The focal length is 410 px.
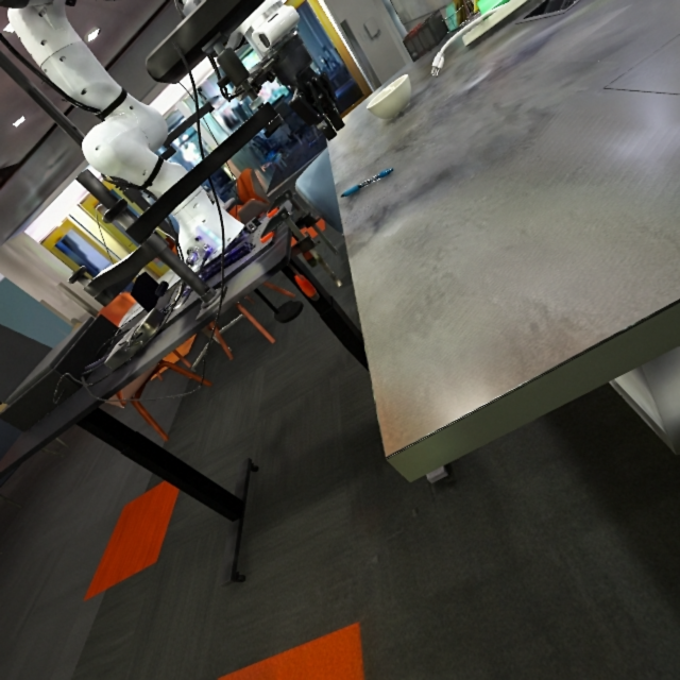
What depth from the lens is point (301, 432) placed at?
2.133 metres

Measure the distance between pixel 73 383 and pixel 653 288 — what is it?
4.833ft

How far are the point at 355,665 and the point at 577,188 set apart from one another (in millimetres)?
1359

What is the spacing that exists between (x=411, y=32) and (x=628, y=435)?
156.6 centimetres

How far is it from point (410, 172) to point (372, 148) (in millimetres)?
373

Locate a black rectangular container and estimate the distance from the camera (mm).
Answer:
[434, 29], 1512 mm

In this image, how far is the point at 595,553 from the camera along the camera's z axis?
3.350ft

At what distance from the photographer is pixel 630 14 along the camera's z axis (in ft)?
1.980

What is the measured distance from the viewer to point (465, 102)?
0.816 metres

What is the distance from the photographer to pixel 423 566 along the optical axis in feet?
4.147

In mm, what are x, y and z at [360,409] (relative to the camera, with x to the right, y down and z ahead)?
(99, 332, 1963)

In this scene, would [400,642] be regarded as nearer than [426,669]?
No

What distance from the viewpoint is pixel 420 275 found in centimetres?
46.8

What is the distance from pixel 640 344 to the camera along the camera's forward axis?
27.0 centimetres

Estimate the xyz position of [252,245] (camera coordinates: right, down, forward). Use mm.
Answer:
(-238, -255, 1117)

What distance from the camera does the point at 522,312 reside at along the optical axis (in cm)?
32.9

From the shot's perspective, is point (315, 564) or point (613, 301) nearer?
point (613, 301)

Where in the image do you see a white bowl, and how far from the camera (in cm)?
[401, 89], 107.2 cm

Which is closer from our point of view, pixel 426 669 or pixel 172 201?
pixel 172 201
